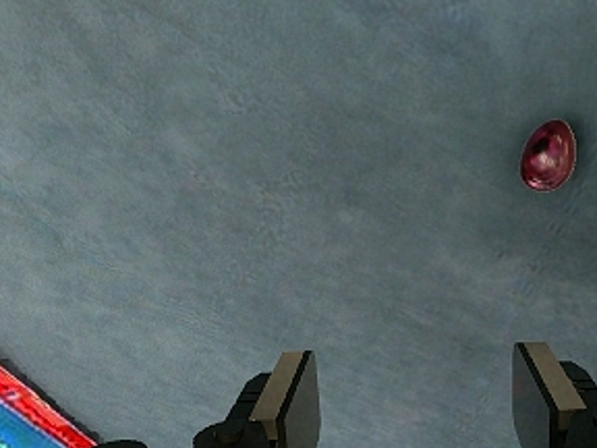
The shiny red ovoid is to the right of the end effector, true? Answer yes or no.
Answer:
yes
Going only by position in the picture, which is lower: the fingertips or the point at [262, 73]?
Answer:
In the picture, the fingertips appear lower than the point at [262, 73].
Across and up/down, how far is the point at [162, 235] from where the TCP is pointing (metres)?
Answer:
To line the gripper up with the point at [162, 235], it should move 0.105 m to the left and 0.008 m up.
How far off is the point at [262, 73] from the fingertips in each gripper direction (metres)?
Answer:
To touch the point at [262, 73], the robot must shift its gripper 0.051 m to the left, 0.072 m up and 0.098 m forward.
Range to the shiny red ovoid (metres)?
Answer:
Along the camera's viewing axis, the shiny red ovoid is 0.203 m out.
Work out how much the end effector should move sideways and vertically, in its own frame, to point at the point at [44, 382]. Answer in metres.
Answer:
Aligning the claw with the point at [44, 382] in the tool frame takes 0.206 m to the left and 0.091 m down.
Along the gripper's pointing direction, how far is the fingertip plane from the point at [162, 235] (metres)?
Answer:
The approach-axis offset between the TCP and the point at [162, 235] is 0.138 m.
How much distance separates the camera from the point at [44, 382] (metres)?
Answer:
The camera sees the point at [44, 382] at a depth of 0.379 m.
